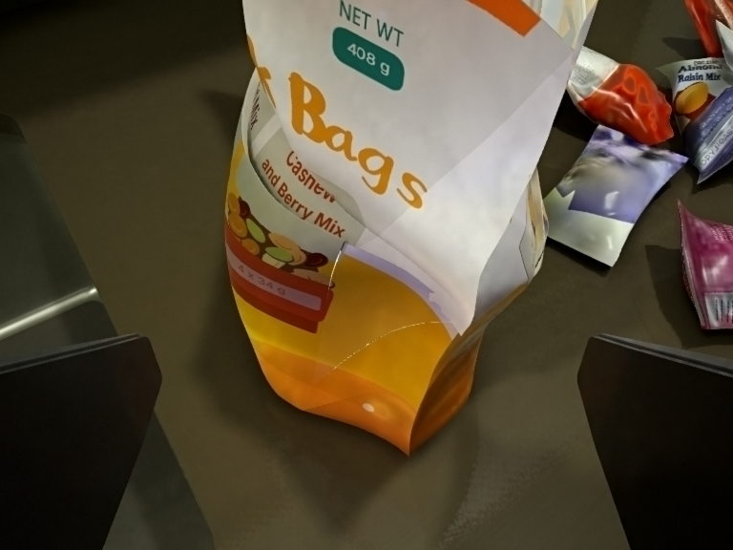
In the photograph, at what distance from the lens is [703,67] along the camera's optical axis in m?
0.435

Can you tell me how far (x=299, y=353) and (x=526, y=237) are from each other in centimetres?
13.1

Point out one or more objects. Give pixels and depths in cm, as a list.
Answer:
- big packet [402, 225]: 18.7 cm

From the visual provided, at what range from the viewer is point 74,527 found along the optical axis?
0.284 feet

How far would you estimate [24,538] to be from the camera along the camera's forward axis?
0.075 metres

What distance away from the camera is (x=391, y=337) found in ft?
0.855

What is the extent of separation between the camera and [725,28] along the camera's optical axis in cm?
45.2

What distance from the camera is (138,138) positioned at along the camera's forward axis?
449 millimetres

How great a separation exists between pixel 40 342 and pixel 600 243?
503mm

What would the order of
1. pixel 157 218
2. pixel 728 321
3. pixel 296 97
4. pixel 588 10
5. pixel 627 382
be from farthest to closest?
pixel 157 218 > pixel 728 321 > pixel 296 97 > pixel 588 10 > pixel 627 382

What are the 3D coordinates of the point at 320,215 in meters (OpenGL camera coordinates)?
(-0.016, 0.021, -0.232)

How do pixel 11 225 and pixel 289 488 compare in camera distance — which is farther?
pixel 11 225

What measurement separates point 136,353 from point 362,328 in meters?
0.166

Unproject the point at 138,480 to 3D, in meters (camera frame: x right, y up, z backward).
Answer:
(-0.182, -0.165, -0.528)

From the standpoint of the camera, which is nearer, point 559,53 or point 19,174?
point 559,53

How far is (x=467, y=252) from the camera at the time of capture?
6.66 inches

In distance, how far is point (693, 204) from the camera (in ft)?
1.330
